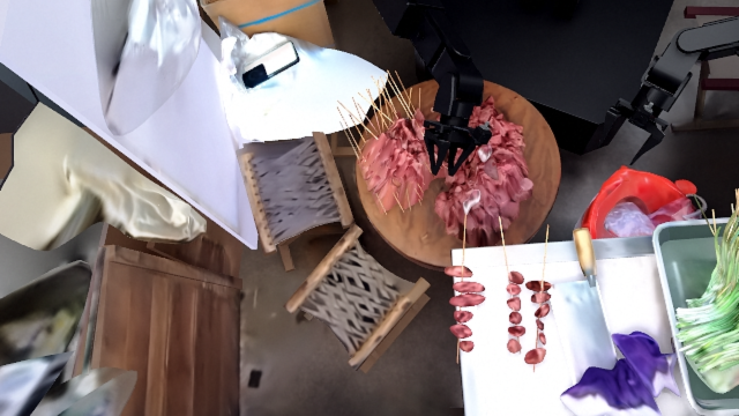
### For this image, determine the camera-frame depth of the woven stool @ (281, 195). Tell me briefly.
1.60 m, roughly.

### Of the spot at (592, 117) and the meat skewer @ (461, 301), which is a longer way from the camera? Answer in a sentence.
The more distant is the spot at (592, 117).

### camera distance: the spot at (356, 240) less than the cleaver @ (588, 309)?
no

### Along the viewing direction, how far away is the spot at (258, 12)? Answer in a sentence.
I'd say 1.66 m.

